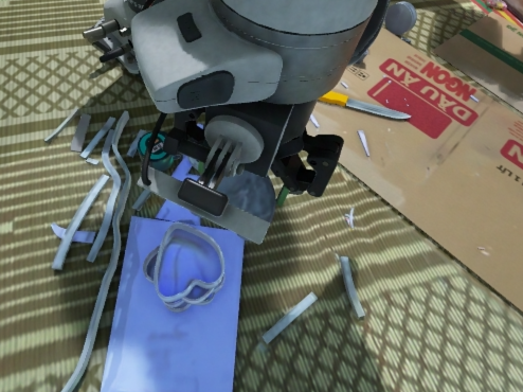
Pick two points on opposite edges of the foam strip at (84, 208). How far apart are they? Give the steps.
Actual size ≈ 15.0 cm
Endpoints: (54, 268), (103, 174)
Size in pixels = √((103 − 54)² + (268 − 174)²) = 106 px
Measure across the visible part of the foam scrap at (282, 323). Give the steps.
Actual size ≈ 9.2 cm
Endpoints: (263, 340), (315, 294)
Size in pixels = √((315 − 263)² + (340 − 294)²) = 69 px
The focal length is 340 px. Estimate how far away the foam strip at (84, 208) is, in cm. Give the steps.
Depth = focal length × actual size ÷ size in pixels = 340 × 15.0 ÷ 106 = 48.1 cm
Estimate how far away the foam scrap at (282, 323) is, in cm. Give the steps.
Depth = focal length × actual size ÷ size in pixels = 340 × 9.2 ÷ 69 = 45.3 cm
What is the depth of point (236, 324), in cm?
42.5
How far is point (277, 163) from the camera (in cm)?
28.5
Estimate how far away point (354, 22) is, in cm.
15.8
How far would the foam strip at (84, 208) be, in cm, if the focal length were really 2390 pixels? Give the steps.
Depth = focal length × actual size ÷ size in pixels = 2390 × 15.0 ÷ 106 = 338.2 cm
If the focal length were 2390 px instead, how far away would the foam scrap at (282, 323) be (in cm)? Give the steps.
Depth = focal length × actual size ÷ size in pixels = 2390 × 9.2 ÷ 69 = 318.7 cm
